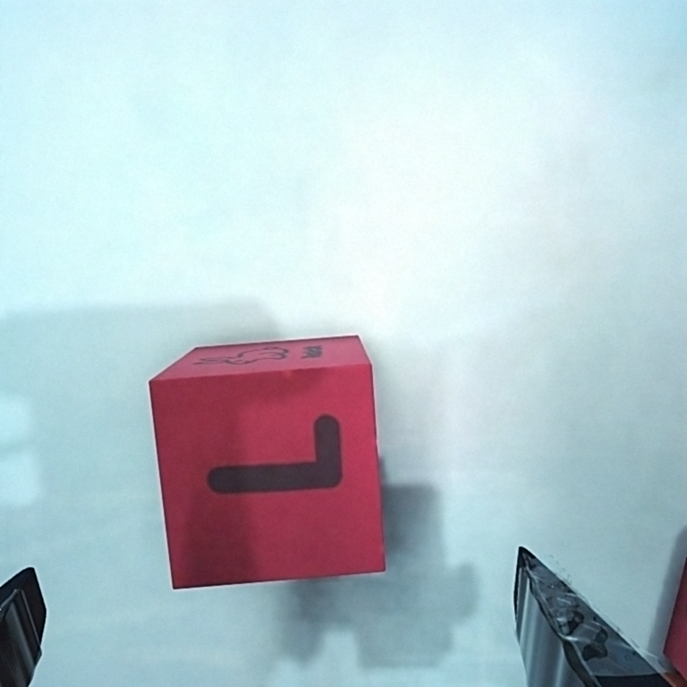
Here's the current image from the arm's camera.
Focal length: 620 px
The point at 4,386 lies to the gripper's left.
For alignment with the point at 395,278, the direction of travel is right.
In its own frame, the gripper should go toward the point at 665,310 by 11.2 cm to the right and 0.8 cm up.
The red letter block at 295,475 lies at roughly 14.1 cm from the camera.
The approach-axis offset between the TCP and the point at 665,310 is 9.5 cm.
